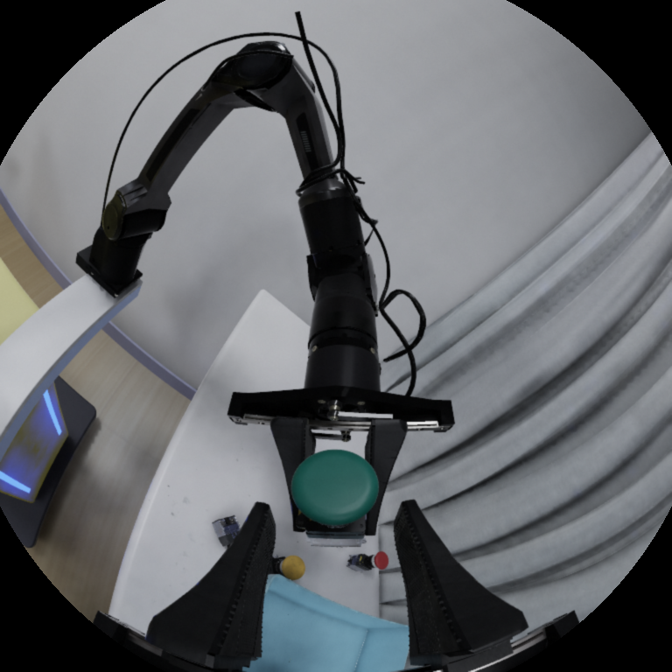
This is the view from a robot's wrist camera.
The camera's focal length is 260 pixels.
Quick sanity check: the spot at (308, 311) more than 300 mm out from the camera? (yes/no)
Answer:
yes
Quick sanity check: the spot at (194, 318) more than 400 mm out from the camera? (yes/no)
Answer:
yes
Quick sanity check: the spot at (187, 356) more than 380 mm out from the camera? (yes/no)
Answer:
yes
